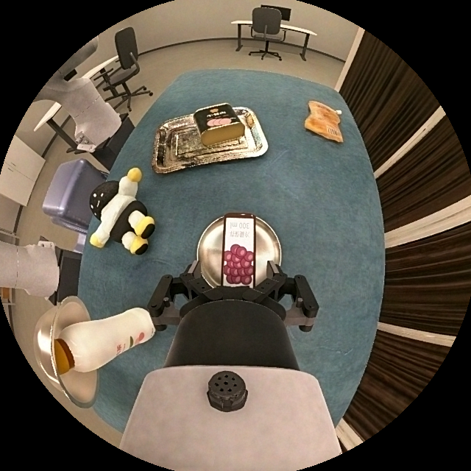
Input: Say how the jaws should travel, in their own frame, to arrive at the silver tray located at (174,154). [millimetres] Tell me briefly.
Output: Shift 137mm to the left, 184mm up and 174mm forward.
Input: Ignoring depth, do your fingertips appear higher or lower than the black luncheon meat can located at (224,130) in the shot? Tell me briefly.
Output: In the shot, the fingertips appear lower than the black luncheon meat can located at (224,130).
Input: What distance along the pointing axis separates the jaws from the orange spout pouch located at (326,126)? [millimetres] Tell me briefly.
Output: Approx. 204mm.
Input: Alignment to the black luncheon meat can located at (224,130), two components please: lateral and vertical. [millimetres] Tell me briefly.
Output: Shift 22mm to the left and 228mm up.
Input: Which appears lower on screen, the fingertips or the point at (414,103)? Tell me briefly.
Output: In the picture, the fingertips appear lower than the point at (414,103).
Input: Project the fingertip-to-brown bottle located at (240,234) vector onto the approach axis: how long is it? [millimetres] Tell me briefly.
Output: I'd say 32mm.
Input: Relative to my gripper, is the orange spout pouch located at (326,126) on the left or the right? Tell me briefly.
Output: For the orange spout pouch located at (326,126), it's right.
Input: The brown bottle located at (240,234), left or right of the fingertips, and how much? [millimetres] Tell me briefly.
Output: Close to 9mm to the right.
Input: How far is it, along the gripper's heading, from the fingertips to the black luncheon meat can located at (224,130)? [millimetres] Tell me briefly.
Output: It's 154mm.
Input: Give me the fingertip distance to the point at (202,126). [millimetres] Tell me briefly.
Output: Roughly 285mm.
